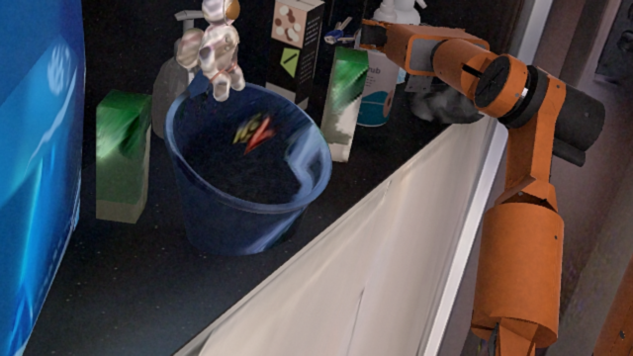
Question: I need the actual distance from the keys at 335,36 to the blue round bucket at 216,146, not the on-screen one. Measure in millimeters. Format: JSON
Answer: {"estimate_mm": 503}

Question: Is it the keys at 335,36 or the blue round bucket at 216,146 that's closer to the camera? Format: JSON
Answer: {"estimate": "blue round bucket"}

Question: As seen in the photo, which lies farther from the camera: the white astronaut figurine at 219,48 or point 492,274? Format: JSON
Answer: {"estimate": "white astronaut figurine at 219,48"}

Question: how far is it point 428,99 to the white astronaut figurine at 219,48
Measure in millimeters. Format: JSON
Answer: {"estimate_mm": 461}

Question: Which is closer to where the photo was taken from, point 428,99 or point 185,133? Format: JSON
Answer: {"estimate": "point 185,133"}

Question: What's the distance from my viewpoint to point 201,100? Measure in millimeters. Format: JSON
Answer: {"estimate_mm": 765}

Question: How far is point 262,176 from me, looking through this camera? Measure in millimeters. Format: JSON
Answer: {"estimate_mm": 813}

